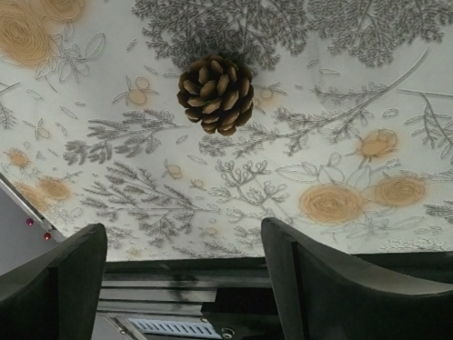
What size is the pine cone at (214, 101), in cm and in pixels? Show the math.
True span ≈ 3.9 cm
Edges: (209, 134), (221, 57)
Span in pixels = √((221 − 209)² + (134 − 57)²) = 78 px
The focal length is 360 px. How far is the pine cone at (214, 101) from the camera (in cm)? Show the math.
Distance from the camera = focal length × true span ÷ span in pixels = 360 × 3.9 ÷ 78 = 18.0 cm
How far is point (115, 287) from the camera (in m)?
0.438
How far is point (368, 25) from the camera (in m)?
0.161
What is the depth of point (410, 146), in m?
0.196
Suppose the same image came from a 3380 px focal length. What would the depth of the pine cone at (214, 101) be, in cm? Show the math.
Distance from the camera = focal length × true span ÷ span in pixels = 3380 × 3.9 ÷ 78 = 169.0 cm
